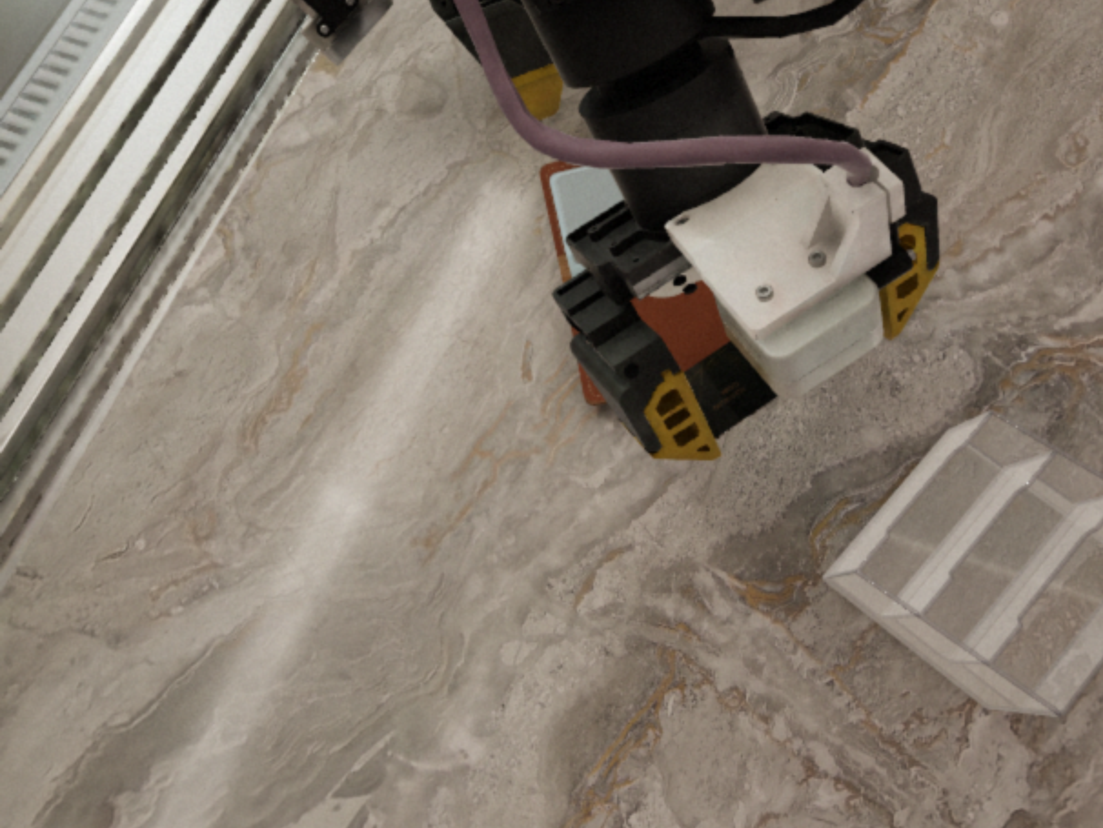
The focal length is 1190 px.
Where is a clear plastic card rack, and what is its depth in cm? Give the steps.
Location: (1036, 530)
Opposite edges: (930, 664), (1084, 463)
Size in the image = sqrt((1084 - 930)^2 + (664 - 463)^2) = 253 px
Physical size ≈ 10.8 cm
Distance from the camera = focal length * physical size / size in the image = 1190 * 10.8 / 253 = 50.8 cm
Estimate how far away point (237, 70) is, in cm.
68.4
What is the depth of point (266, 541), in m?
0.574
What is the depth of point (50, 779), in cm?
54.0
